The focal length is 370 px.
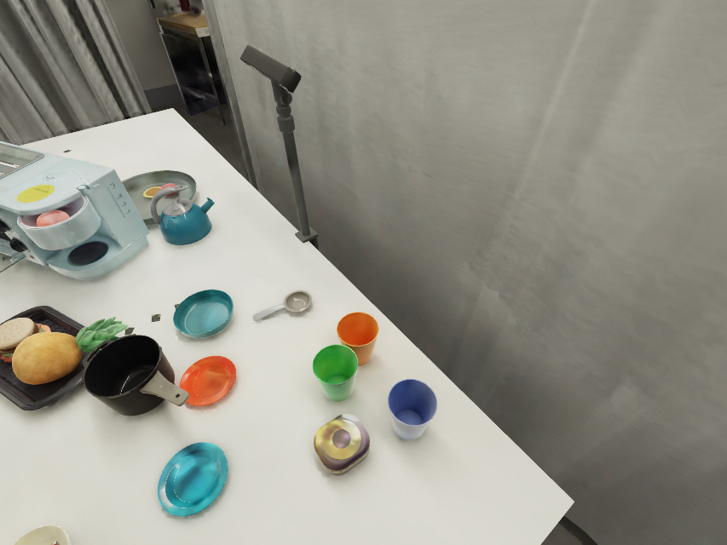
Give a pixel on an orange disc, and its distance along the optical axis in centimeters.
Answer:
[209, 380], 66.2 centimeters

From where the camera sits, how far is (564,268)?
0.709 meters

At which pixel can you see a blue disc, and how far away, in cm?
[180, 494], 53.5 cm

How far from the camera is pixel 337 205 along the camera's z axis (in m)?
1.360

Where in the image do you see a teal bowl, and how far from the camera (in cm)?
[191,316], 76.6 cm

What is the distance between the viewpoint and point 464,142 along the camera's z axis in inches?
30.26

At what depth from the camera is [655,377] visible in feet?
2.177

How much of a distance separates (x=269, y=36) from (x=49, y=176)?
31.39 inches

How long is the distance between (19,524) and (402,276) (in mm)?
989

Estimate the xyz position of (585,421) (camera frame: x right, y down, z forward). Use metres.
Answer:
(0.519, 0.348, 0.860)

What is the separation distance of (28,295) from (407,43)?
989mm

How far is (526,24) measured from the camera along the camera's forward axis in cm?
57.2

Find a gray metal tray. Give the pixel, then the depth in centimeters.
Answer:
[1, 163], 84.2 centimeters

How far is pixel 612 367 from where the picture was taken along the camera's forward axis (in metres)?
0.738

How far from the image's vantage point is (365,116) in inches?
39.15

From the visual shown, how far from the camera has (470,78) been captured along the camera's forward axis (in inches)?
27.25

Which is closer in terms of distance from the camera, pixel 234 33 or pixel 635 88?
pixel 635 88

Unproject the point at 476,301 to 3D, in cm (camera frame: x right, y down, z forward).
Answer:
(29.8, 7.8, 97.8)

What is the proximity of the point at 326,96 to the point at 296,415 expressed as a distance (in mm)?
902

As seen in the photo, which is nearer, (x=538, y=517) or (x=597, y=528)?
(x=538, y=517)

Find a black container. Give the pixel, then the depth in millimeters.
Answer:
[128,361], 659 millimeters

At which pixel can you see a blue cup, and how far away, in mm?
(406, 396), 595 mm

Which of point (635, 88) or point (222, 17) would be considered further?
point (222, 17)
